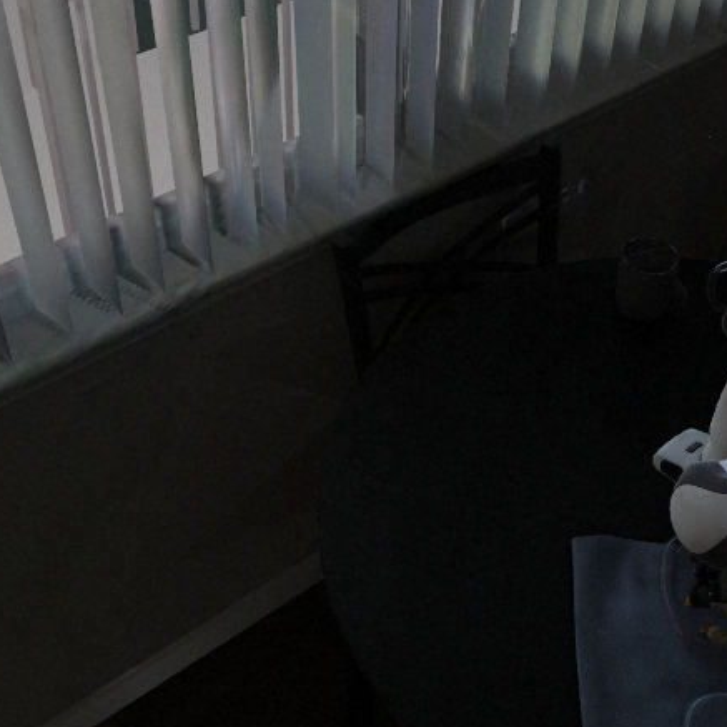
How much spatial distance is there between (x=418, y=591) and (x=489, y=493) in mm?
189

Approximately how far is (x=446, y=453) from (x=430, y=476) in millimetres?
50

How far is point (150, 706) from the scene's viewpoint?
215.9 cm

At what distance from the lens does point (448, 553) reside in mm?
1503

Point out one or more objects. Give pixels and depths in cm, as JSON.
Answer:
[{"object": "chair", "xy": [363, 243], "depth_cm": 178.6}, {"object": "grey mug", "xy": [636, 265], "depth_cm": 184.8}]

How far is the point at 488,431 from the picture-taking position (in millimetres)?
1661

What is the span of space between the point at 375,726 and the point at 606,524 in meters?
0.80

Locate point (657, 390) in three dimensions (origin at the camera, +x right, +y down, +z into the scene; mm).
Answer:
(428, 39, 1728)

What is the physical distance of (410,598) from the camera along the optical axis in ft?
4.76

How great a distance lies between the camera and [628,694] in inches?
53.26

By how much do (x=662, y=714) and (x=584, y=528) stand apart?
0.28m

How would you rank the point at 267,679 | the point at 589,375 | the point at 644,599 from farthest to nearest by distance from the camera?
the point at 267,679, the point at 589,375, the point at 644,599

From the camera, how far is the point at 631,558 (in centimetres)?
149.1

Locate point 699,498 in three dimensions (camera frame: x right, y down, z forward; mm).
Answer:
(306, 123, 1086)

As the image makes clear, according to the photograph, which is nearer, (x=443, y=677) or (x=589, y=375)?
(x=443, y=677)

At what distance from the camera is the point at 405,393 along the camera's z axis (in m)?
1.71

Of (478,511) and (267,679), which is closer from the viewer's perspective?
(478,511)

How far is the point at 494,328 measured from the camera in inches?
71.75
